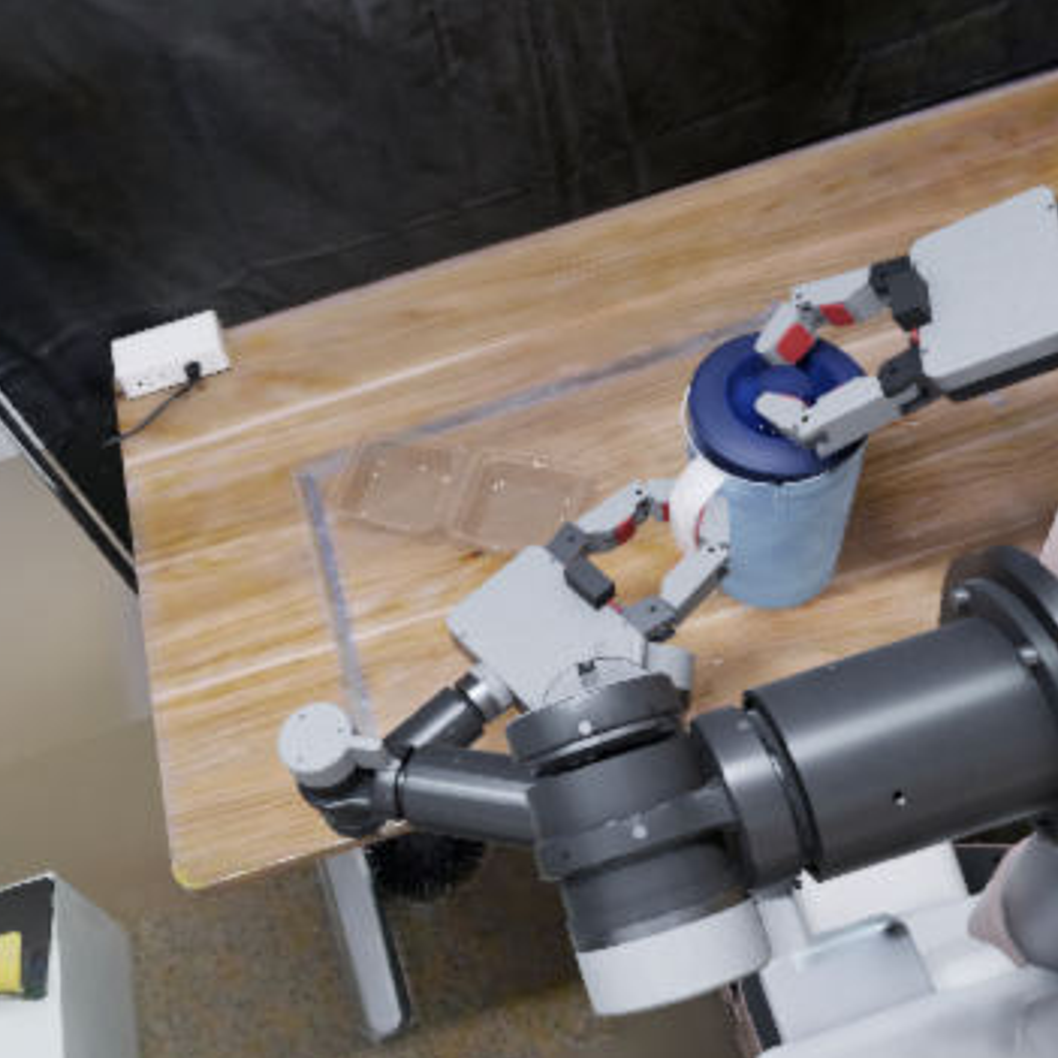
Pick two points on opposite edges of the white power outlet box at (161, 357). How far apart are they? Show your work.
Actual size ≈ 14.6 cm
Endpoints: (115, 372), (225, 338)
Size in the image = √((225 - 115)² + (372 - 338)²) = 115 px
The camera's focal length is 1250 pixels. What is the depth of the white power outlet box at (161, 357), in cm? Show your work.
Depth = focal length × actual size / size in the image = 1250 × 14.6 / 115 = 158.7 cm
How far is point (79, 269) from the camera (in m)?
1.52
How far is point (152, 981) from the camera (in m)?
2.06
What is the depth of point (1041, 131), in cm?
160.6
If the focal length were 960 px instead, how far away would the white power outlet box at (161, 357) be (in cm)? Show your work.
Depth = focal length × actual size / size in the image = 960 × 14.6 / 115 = 121.9 cm
